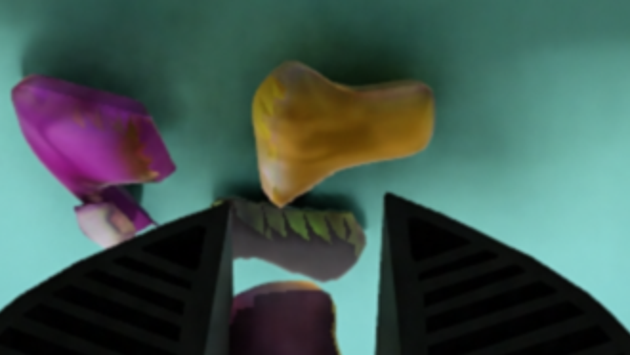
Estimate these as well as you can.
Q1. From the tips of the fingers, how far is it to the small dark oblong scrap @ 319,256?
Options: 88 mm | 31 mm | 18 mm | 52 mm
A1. 52 mm

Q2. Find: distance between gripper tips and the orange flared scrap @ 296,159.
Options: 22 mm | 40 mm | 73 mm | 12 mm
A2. 40 mm

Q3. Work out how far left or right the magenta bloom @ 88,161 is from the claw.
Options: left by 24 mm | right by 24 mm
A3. left by 24 mm

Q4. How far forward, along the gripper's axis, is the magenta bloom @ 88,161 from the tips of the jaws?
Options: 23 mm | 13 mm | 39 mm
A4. 39 mm

